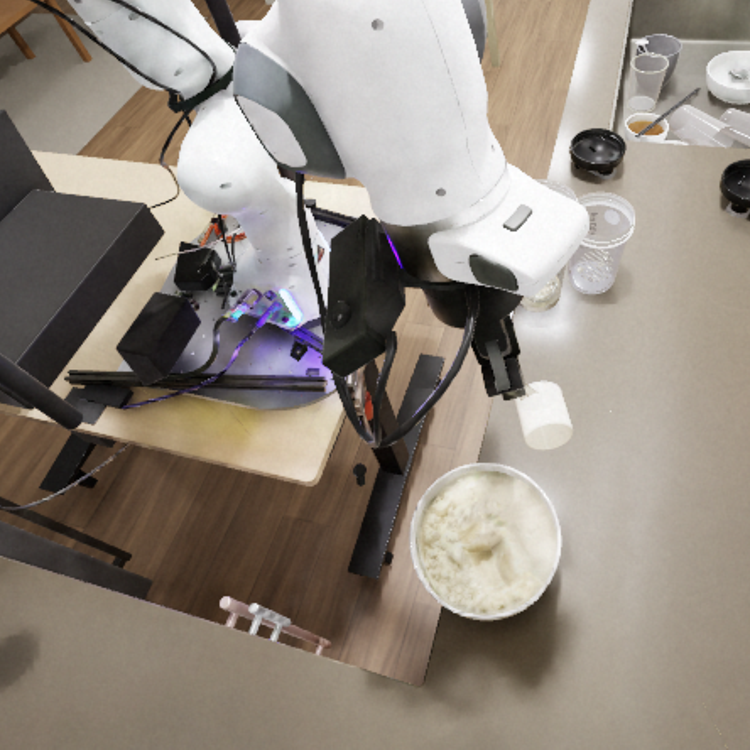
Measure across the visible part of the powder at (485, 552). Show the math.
Physical span ≈ 15.2 cm
Edges: (485, 471), (485, 614)
Apparent span = 614 − 471 = 143 px
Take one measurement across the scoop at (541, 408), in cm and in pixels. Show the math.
Physical span ≈ 6.4 cm
Edges: (534, 382), (552, 448)
Apparent span = √((552 − 534)² + (448 − 382)²) = 68 px
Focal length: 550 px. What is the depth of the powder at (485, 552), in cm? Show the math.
Depth = focal length × physical span ÷ apparent span = 550 × 15.2 ÷ 143 = 58.5 cm
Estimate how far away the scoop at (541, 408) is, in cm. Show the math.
Depth = focal length × physical span ÷ apparent span = 550 × 6.4 ÷ 68 = 51.8 cm
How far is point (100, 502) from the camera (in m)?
1.76
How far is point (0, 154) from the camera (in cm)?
113.7
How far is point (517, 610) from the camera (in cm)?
55.0
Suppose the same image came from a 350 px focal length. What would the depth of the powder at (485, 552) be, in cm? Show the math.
Depth = focal length × physical span ÷ apparent span = 350 × 15.2 ÷ 143 = 37.2 cm
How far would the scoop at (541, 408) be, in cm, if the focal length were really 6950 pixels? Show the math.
Depth = focal length × physical span ÷ apparent span = 6950 × 6.4 ÷ 68 = 654.1 cm
